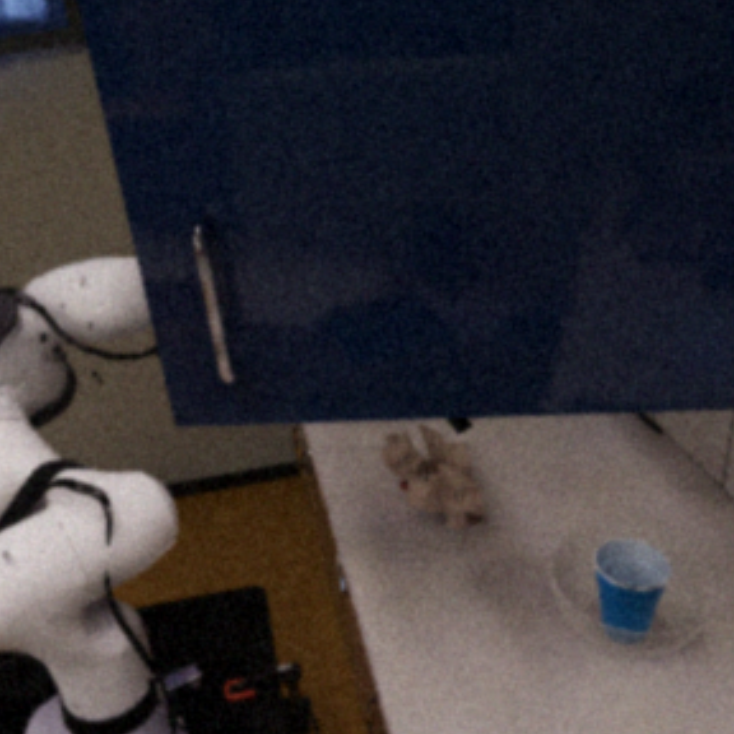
Q: what is distance of point 556,454 to the camera
A: 6.849 m
B: 1.435 m
C: 3.135 m
A: B
Q: i need the depth for the blue cup at 618,574
A: 0.287 m
B: 0.559 m
C: 1.087 m
D: 0.148 m
A: C
Q: Could you estimate how far the crumpled beige wad at 442,493 is from the camera?
A: 0.712 m
B: 1.301 m
C: 2.378 m
D: 4.346 m
A: B
Q: What's the depth of point 312,159 in this frame?
A: 0.218 m
B: 0.106 m
C: 0.448 m
D: 0.051 m
A: C
Q: What's nearer the camera in this picture, point 628,289 or point 431,612?
A: point 628,289
B: point 431,612
A: A
